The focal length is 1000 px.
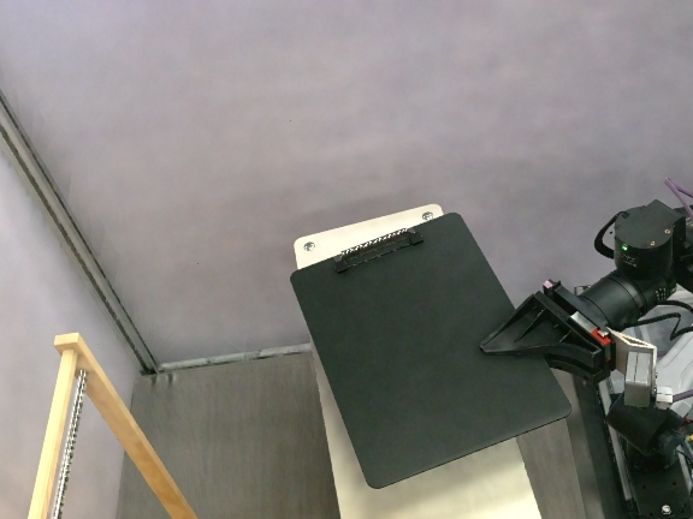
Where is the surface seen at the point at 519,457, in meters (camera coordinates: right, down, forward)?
(0.182, 0.208, 1.064)

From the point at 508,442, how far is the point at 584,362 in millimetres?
126

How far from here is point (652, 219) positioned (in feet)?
3.346

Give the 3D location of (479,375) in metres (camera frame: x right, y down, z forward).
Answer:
(0.138, 0.120, 1.047)

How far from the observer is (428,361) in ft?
3.512

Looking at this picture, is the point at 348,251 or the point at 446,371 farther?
the point at 348,251

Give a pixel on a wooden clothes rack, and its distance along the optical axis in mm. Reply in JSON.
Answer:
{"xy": [102, 391], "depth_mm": 1007}

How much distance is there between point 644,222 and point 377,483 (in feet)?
1.224

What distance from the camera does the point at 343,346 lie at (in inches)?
43.51

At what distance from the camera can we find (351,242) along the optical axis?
1.310 meters

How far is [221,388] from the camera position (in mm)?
1648

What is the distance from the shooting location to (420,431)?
1016 millimetres

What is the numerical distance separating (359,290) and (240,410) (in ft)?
1.763

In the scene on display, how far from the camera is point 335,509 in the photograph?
4.810 ft

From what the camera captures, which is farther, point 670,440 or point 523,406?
point 670,440

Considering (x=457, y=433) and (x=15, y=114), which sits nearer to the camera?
(x=457, y=433)

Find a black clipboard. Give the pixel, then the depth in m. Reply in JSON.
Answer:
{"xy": [421, 382], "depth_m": 1.054}

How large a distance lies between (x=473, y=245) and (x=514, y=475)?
0.875 feet

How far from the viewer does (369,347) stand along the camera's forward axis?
1097 millimetres
